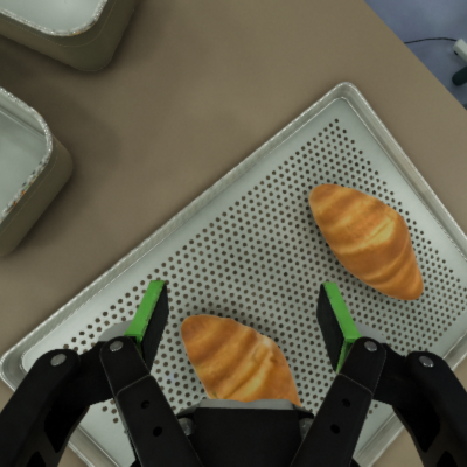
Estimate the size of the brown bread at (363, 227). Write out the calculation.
Physical size: about 13.2 cm
Edges: (337, 184), (407, 299)
Size in the image = sqrt((407 - 337)^2 + (299 - 184)^2) = 135 px
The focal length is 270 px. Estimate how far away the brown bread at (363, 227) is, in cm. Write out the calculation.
Distance = focal length * physical size / size in the image = 270 * 13.2 / 135 = 26.4 cm
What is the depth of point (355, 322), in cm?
12.3
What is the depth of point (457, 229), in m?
0.298
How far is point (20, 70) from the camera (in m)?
0.238
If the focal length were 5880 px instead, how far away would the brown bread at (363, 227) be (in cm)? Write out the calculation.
Distance = focal length * physical size / size in the image = 5880 * 13.2 / 135 = 574.9 cm
